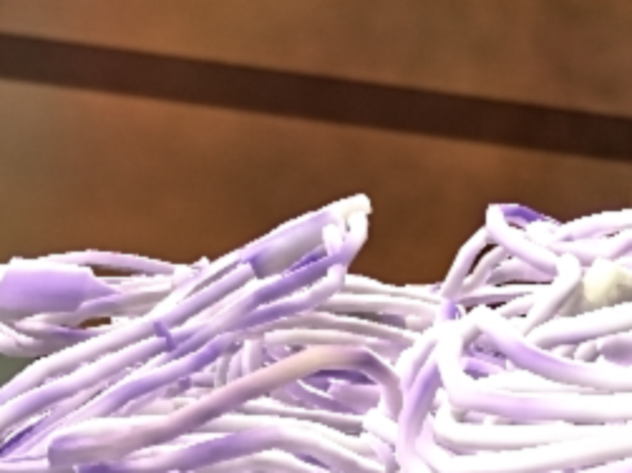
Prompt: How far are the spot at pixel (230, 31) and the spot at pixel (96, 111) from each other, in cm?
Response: 4.4 centimetres.

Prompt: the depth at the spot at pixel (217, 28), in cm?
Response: 38.8 centimetres.

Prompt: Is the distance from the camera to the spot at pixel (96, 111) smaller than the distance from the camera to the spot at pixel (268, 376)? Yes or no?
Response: No.

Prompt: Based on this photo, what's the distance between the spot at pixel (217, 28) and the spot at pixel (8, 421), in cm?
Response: 21.7 centimetres.

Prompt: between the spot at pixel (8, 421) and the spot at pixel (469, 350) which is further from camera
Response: The spot at pixel (469, 350).

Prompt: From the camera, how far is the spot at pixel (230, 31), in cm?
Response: 38.8 centimetres.

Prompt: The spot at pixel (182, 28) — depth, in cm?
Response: 38.8 centimetres.

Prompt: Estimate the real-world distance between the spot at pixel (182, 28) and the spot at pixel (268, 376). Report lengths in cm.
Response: 22.8 centimetres.

